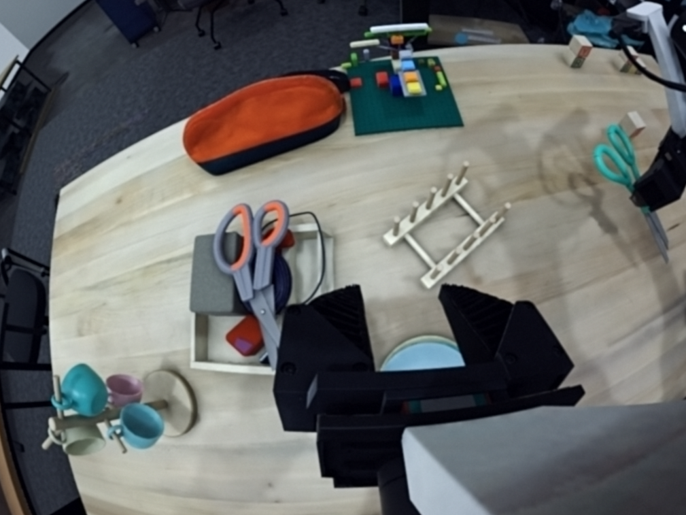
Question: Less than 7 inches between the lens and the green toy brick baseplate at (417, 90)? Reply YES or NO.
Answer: NO

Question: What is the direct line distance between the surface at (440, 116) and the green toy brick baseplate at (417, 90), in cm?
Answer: 7.5 centimeters

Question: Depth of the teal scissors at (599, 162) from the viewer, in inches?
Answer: 10.6 inches

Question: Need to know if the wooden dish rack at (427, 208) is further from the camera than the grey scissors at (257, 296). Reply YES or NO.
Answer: YES

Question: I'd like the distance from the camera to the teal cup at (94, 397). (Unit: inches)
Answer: 8.5 inches

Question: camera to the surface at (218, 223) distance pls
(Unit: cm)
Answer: 42.2 centimeters

